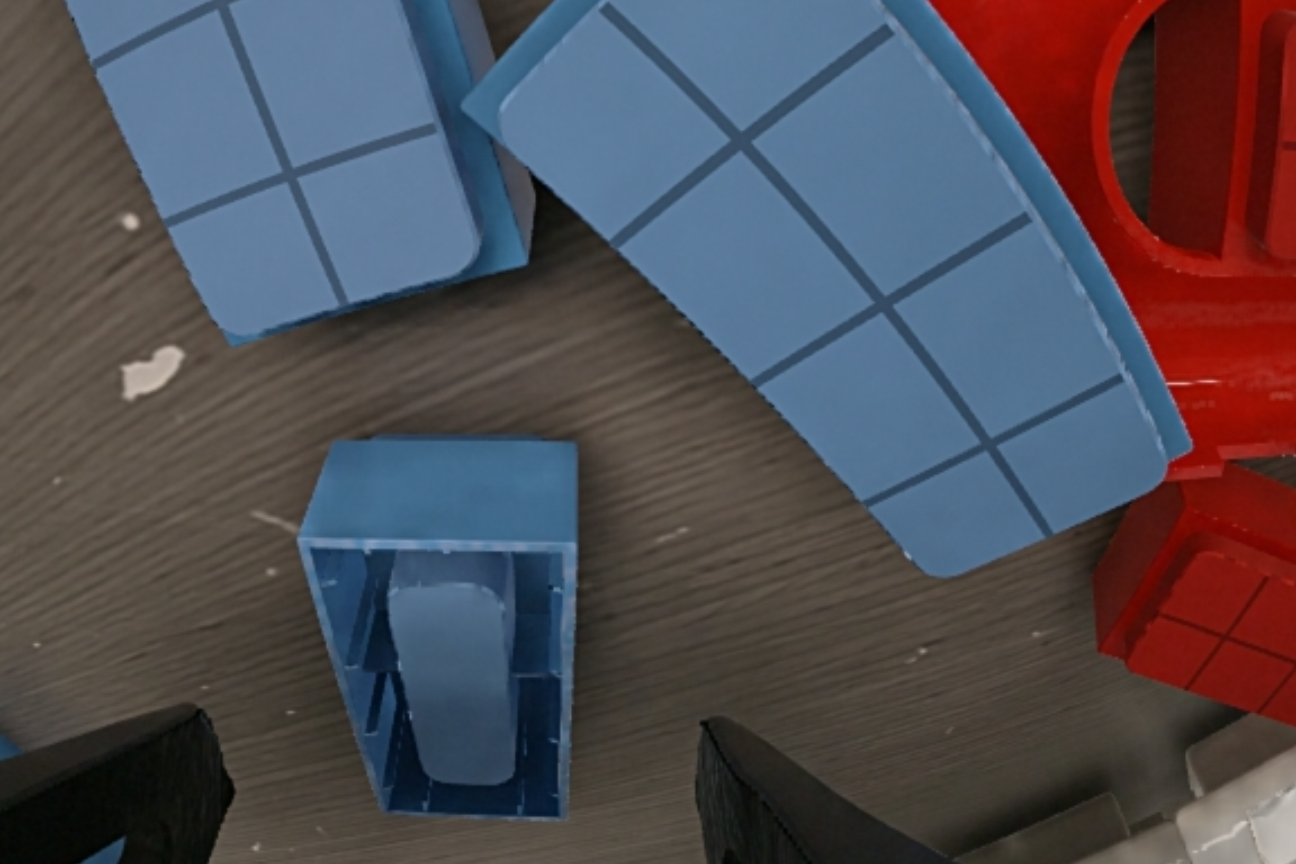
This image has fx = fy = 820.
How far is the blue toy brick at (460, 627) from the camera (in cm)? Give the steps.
Actual span ≈ 3.2 cm
Opposite edges: (322, 627), (573, 627)
Apparent span = 573 - 322 = 251 px
Distance from the camera = focal length * actual span / apparent span = 820 * 3.2 / 251 = 10.5 cm
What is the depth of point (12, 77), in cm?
7.1
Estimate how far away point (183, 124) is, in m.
0.056
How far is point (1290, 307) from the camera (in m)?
0.079
